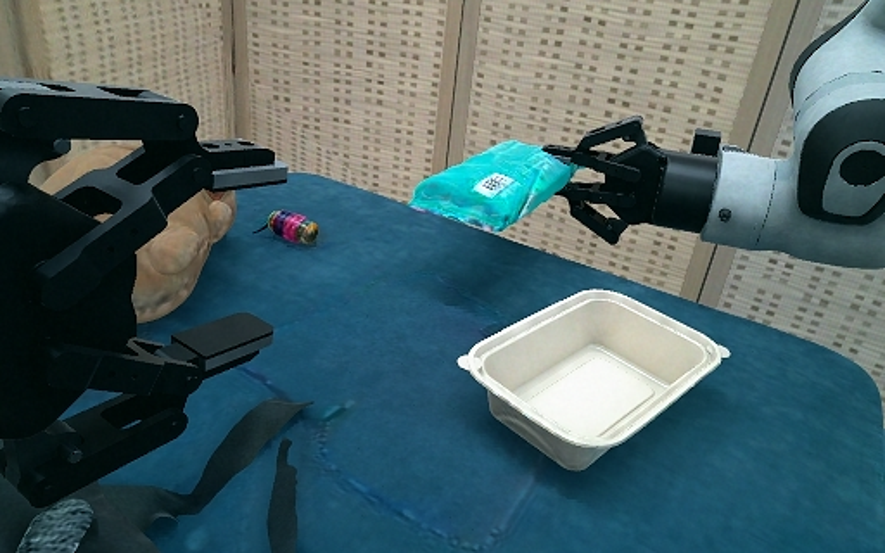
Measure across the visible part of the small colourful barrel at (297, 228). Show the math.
Actual size ≈ 5.3 cm
Endpoints: (268, 221), (317, 233)
Apparent size = √((317 − 268)² + (233 − 221)²) = 50 px
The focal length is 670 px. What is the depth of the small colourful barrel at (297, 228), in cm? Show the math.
Depth = focal length × actual size / apparent size = 670 × 5.3 / 50 = 71.0 cm
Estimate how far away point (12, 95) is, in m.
0.172
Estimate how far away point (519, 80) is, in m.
1.093
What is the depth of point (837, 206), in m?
0.554
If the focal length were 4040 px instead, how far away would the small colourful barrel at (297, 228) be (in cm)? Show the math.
Depth = focal length × actual size / apparent size = 4040 × 5.3 / 50 = 428.2 cm
